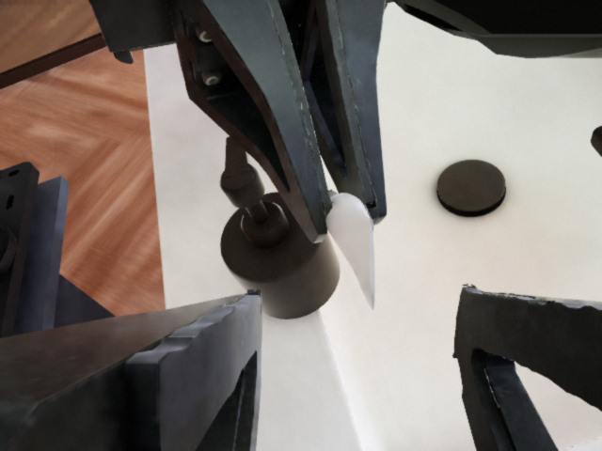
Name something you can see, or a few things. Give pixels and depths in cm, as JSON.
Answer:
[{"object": "small white tube", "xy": [355, 240], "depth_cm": 10.3}, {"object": "black drain stopper", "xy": [488, 180], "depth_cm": 50.7}]

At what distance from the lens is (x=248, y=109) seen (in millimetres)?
161

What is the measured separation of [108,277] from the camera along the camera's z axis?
148.2 cm

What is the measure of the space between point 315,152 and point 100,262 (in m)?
1.53

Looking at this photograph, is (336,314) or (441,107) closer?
(336,314)

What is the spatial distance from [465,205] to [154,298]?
108.1 cm

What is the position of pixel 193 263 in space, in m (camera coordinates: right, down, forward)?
(-0.084, 0.030, 0.393)

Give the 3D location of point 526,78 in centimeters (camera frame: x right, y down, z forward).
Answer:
(25.7, -16.8, 57.7)

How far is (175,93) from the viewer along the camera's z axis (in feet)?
1.74

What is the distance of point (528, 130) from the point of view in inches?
21.40

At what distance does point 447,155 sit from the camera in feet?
1.83

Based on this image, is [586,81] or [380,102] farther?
[380,102]

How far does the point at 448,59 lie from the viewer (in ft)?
2.09

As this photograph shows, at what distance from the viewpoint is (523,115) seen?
55.6cm

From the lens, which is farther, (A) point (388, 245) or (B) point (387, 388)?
(A) point (388, 245)

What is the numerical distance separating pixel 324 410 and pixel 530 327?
10.01 inches

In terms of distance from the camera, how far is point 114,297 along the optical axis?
1.44 metres

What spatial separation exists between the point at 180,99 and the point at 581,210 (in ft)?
1.34
